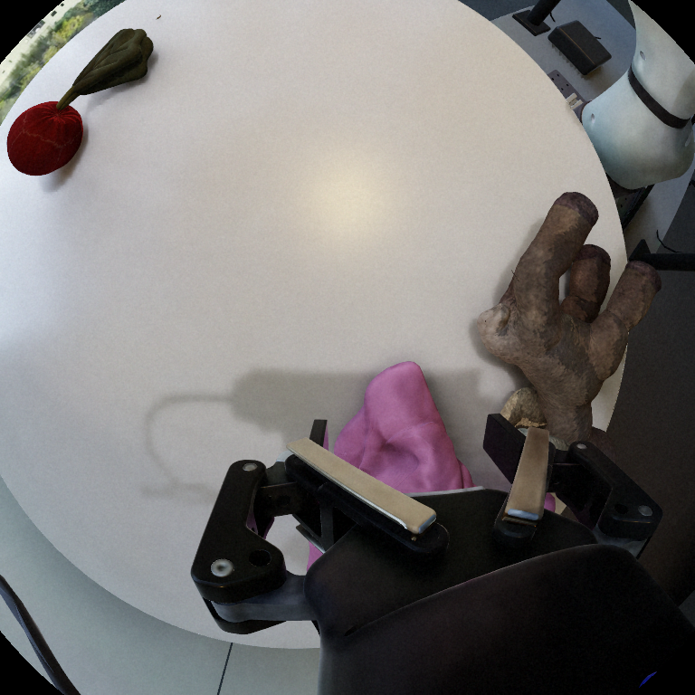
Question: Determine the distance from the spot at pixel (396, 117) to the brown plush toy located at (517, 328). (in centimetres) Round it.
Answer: 17 cm

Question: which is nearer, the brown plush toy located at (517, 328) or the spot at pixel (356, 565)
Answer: the spot at pixel (356, 565)

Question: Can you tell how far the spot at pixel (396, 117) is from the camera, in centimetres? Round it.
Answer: 18 cm

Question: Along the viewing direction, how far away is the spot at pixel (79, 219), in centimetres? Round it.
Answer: 19 cm

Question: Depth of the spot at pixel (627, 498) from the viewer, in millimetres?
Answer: 63 mm

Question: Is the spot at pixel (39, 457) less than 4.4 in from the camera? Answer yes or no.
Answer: no

